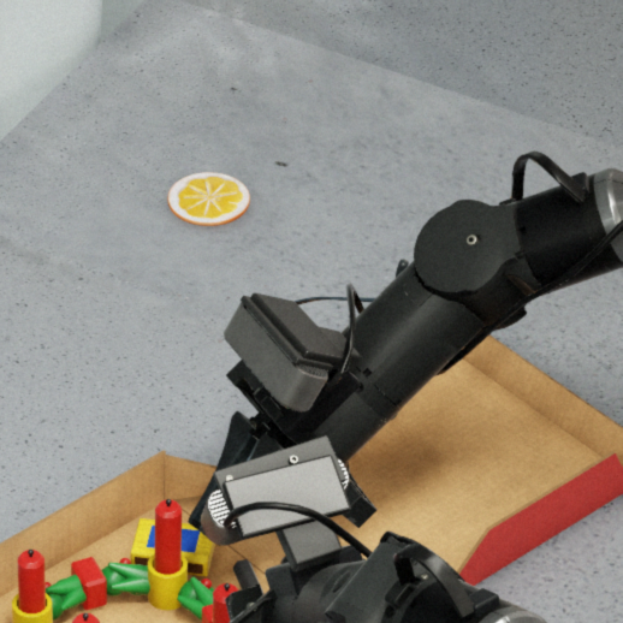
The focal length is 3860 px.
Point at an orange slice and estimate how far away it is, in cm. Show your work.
Pixel: (208, 193)
Edge pixels: (167, 199), (249, 199)
Apparent span = 249 - 167 = 82 px
Physical span ≈ 5.6 cm
Depth = focal length × physical span / apparent span = 3860 × 5.6 / 82 = 263.6 cm
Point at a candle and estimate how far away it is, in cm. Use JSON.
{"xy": [168, 557], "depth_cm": 231.2}
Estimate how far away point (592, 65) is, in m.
2.728
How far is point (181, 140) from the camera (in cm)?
267.9
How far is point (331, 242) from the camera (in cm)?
259.3
